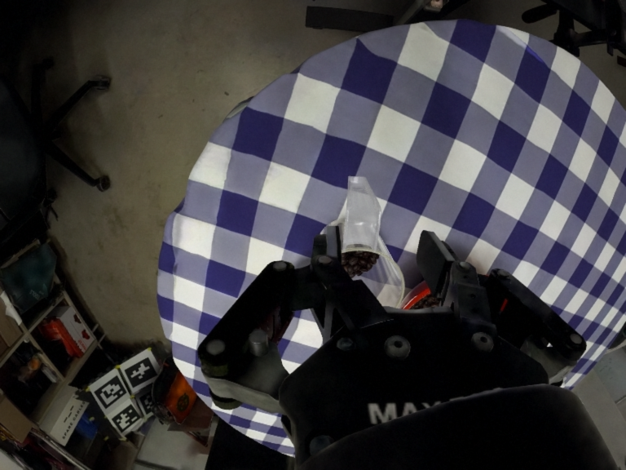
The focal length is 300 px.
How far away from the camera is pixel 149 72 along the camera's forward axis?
0.864 m

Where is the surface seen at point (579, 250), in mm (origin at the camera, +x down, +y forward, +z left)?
(23, 299, -378)

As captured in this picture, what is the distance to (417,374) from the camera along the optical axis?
7.1 centimetres

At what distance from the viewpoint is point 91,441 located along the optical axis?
1034mm

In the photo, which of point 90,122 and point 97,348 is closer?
point 90,122

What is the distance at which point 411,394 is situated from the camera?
65 millimetres

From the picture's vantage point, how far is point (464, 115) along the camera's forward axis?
0.245m

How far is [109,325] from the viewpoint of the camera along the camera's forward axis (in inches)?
57.13

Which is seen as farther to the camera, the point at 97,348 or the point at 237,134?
the point at 97,348

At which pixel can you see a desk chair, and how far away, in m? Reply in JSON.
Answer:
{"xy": [28, 146], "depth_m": 0.581}

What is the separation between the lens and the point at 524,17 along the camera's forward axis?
0.290m

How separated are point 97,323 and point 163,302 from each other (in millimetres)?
1655

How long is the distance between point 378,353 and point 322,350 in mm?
18

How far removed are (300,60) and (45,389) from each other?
195.3 centimetres

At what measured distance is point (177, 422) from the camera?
3.962 ft

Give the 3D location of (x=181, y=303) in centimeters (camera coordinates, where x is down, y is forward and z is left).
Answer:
(9.1, 36.2, 17.7)

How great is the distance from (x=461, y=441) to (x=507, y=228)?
335 mm
